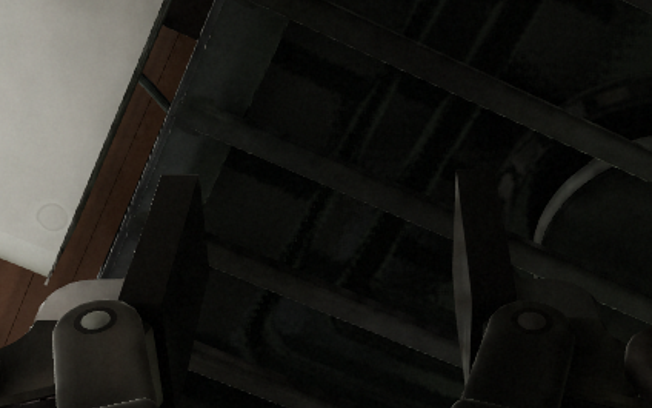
As for point (486, 88) and point (435, 127), the farther away is point (435, 127).
The stove grate at (214, 99) is at a depth of 344 mm.
The camera depth at point (129, 219) is 373 mm.
